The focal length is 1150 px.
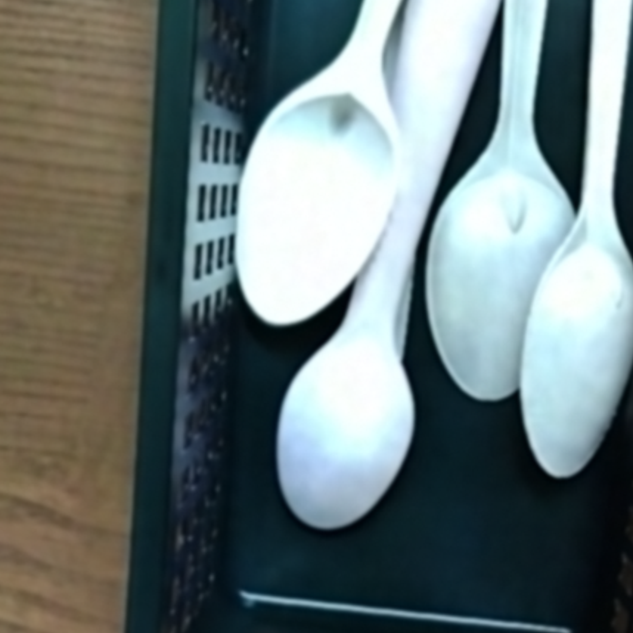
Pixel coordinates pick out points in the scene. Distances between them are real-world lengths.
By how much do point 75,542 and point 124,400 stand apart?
44 mm

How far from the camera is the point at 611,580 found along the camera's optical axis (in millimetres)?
305

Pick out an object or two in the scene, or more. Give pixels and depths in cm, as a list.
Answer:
- spoon (478, 317): 29.8 cm
- dark basket (453, 520): 31.5 cm

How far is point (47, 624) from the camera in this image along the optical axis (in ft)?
1.063

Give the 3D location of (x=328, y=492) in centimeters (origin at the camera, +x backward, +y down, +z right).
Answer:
(-30.1, 4.6, 0.3)

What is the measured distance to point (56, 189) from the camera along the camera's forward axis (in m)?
0.309

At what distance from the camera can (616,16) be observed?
0.970 ft

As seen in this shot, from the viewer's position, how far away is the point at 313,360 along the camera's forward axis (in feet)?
0.979

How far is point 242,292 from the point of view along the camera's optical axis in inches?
12.00

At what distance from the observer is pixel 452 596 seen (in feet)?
1.040

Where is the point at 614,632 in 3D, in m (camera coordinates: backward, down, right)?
(-0.299, 0.080, 0.074)

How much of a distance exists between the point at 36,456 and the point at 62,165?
8.2 centimetres

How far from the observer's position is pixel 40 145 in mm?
307
